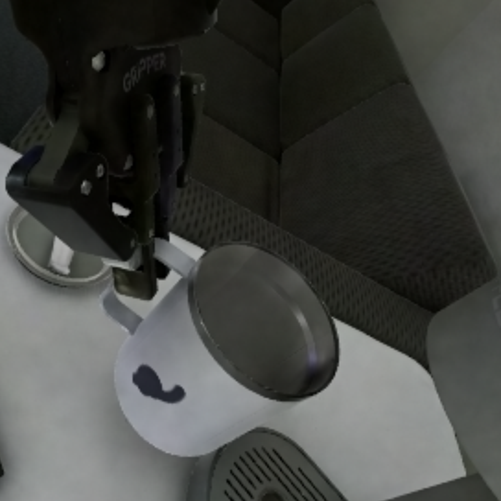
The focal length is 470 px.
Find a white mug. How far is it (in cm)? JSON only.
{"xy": [199, 369], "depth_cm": 21.2}
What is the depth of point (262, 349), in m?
0.293
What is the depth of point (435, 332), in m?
0.188
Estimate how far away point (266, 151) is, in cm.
125.6
